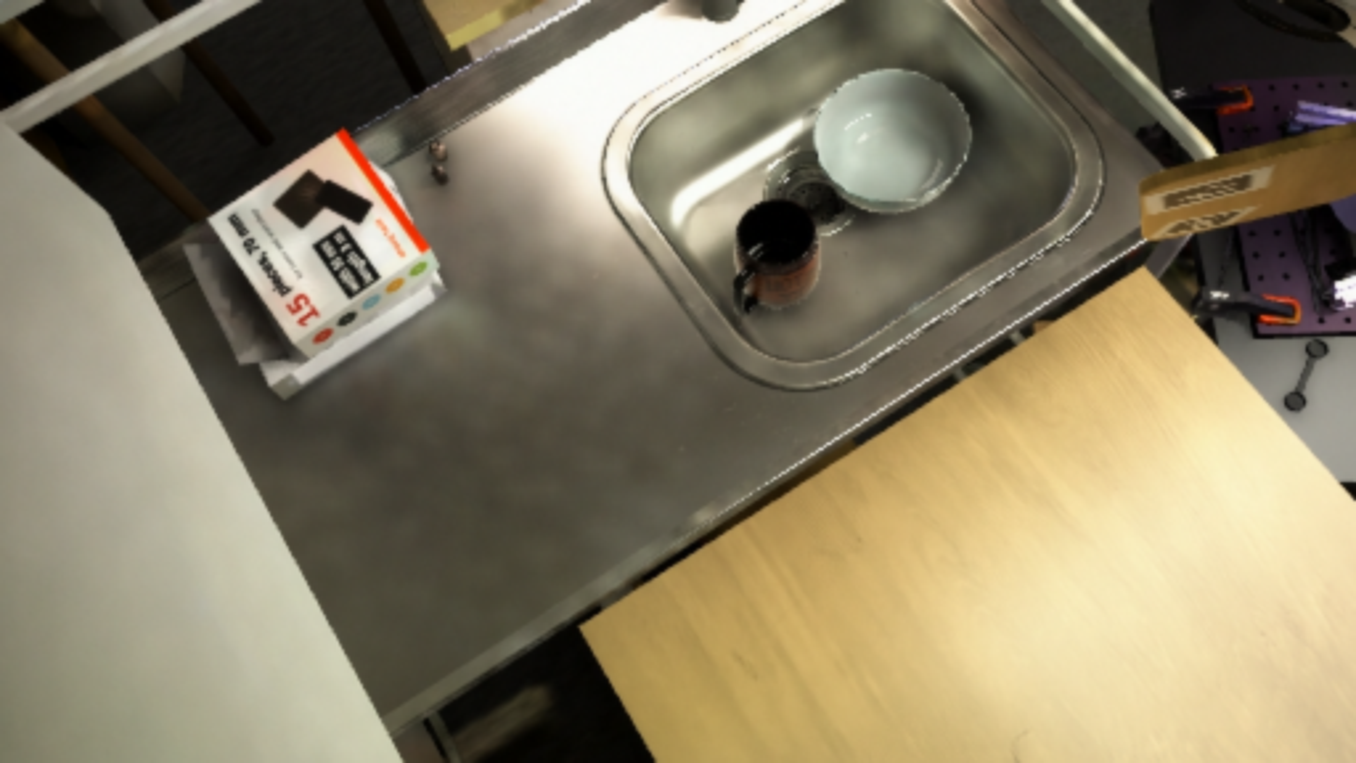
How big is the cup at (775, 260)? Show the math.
Real size: about 12.3 cm
Opposite edges: (775, 199), (775, 309)
Size in the image = 309 - 199 = 110 px
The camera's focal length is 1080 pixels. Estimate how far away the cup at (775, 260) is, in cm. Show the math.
Depth = focal length * real size / size in the image = 1080 * 12.3 / 110 = 120.8 cm
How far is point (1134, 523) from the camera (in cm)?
97.7
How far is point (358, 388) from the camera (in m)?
1.10
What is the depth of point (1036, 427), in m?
1.01
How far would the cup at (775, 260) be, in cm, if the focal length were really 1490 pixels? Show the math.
Depth = focal length * real size / size in the image = 1490 * 12.3 / 110 = 166.6 cm
